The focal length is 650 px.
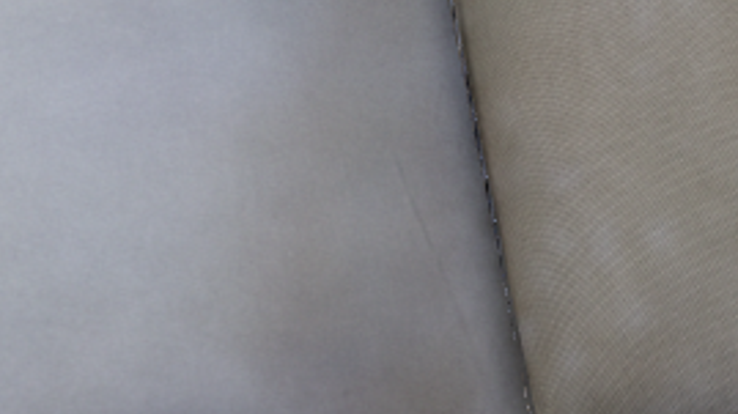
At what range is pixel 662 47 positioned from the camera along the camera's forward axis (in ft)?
0.98

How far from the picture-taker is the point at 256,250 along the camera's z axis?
0.37 metres

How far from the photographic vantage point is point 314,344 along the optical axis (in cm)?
37.1

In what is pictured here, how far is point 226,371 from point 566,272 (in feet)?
0.60

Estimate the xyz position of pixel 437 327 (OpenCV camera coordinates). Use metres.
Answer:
(0.043, 0.073, 0.410)

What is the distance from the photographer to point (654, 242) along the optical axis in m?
0.30

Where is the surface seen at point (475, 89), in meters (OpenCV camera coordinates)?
(0.075, -0.082, 0.445)

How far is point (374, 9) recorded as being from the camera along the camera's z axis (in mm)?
476

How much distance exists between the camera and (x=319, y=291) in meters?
0.38

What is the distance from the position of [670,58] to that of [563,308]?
13.8 cm

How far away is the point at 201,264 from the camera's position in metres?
0.35

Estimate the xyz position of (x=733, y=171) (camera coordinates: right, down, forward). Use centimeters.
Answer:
(15.3, -1.5, 26.9)

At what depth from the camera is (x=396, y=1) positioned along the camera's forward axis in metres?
0.49

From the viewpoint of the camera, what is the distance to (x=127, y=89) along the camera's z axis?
1.204ft
